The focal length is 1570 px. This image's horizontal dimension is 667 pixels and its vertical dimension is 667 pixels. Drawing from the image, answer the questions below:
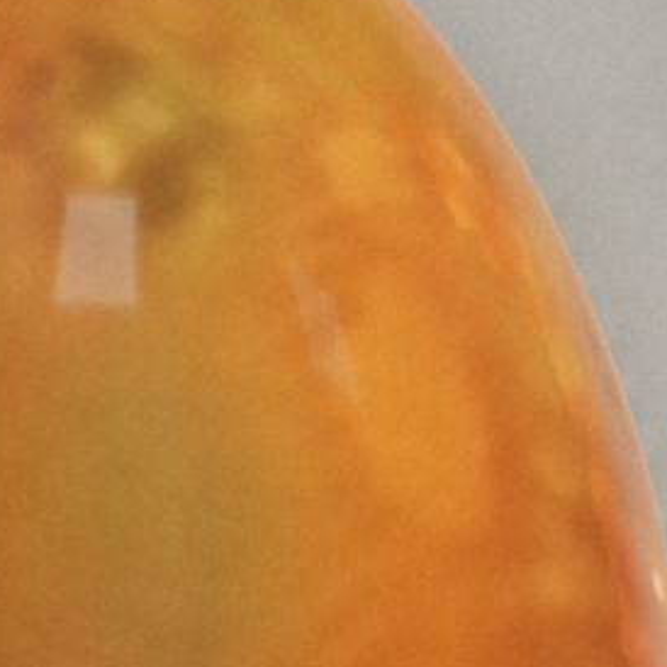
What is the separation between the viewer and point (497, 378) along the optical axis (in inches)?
2.82

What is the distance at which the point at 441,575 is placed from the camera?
0.221ft

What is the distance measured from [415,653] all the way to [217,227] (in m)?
0.02

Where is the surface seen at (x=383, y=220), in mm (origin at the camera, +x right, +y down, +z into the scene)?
(2, -5, 70)

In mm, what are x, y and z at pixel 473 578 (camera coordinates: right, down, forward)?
(6, 11, 68)

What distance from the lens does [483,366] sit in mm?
71

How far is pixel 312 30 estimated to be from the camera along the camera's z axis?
0.241ft

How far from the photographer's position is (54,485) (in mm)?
64

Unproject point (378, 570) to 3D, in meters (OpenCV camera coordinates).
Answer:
(0.002, 0.010, 0.066)

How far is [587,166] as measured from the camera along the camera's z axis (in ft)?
0.42

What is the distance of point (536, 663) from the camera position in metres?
0.07

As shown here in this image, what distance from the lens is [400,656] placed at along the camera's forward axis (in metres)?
0.07

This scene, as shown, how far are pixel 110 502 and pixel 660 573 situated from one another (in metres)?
0.03

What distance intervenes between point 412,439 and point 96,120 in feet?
0.06

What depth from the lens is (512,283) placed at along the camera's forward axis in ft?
0.24
